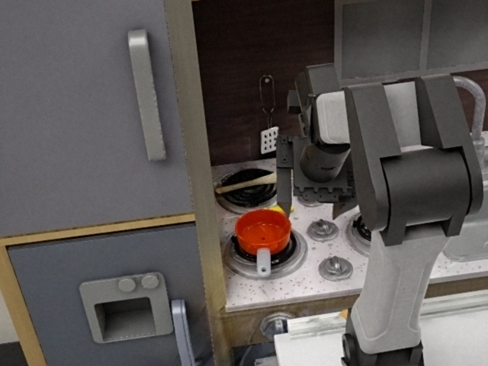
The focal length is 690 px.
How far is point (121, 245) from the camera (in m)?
0.951
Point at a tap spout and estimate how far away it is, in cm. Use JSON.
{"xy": [478, 100], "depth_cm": 117.5}
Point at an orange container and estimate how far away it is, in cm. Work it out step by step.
Position in the image: (273, 237)
Edges: (246, 251), (291, 224)
Size in pixels = sqrt((291 - 246)**2 + (251 - 224)**2) = 52 px
Real size ~ 8.4 cm
Depth = focal length * real size / size in pixels = 690 * 8.4 / 52 = 111.5 cm
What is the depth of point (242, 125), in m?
1.307
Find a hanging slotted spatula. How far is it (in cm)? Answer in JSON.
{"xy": [275, 130], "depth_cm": 130.4}
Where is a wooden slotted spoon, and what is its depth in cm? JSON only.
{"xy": [262, 181], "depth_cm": 125.6}
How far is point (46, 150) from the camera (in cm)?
85.4
